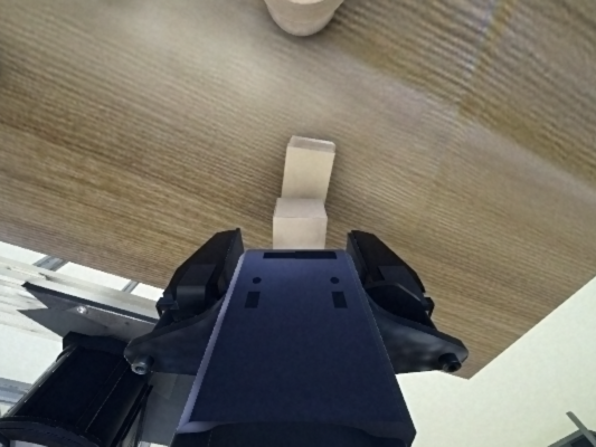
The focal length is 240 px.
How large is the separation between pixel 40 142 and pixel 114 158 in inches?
1.97

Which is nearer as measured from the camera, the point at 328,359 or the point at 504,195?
the point at 328,359

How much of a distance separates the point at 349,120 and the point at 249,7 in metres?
0.087

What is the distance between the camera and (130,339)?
0.241 metres

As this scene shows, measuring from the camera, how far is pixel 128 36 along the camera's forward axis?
5.57 inches

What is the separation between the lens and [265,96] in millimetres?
157

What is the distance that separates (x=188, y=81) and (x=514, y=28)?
200 millimetres

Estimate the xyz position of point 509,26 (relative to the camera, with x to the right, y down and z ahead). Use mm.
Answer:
(124, -116, 142)

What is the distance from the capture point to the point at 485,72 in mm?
152

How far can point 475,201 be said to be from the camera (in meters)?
0.191

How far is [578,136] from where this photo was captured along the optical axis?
0.559 ft

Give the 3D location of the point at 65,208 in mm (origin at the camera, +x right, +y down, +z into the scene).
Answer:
(-188, -12, 190)

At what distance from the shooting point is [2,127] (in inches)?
6.41

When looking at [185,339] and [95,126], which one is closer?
[185,339]

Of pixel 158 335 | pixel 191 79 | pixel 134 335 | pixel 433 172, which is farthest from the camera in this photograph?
pixel 134 335

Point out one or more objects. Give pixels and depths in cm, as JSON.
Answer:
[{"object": "flat block", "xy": [299, 173], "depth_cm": 14.9}]

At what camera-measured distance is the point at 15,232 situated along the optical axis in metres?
0.199

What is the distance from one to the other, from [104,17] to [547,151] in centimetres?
30.2
